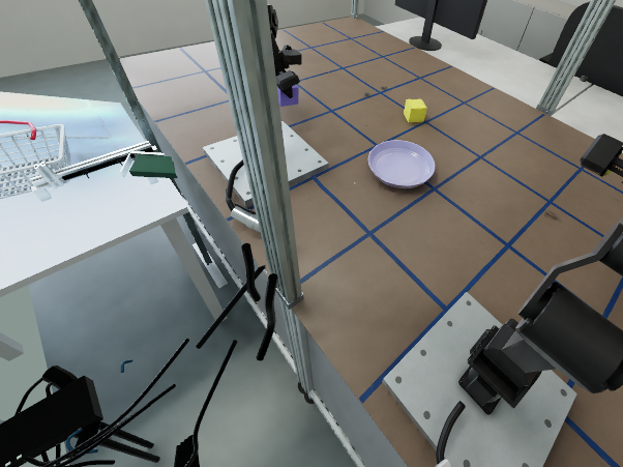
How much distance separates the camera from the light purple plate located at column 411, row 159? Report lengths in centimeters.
92.1 centimeters.
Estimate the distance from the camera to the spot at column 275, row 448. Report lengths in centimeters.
131.4 centimeters.
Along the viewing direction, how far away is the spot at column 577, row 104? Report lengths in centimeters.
123.5 centimeters.
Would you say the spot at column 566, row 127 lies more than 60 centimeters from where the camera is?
Yes.
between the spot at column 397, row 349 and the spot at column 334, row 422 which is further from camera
The spot at column 334, row 422.
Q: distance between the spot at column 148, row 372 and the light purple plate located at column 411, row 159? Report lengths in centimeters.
126.0 centimeters.
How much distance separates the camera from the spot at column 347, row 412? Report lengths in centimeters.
93.3 centimeters.
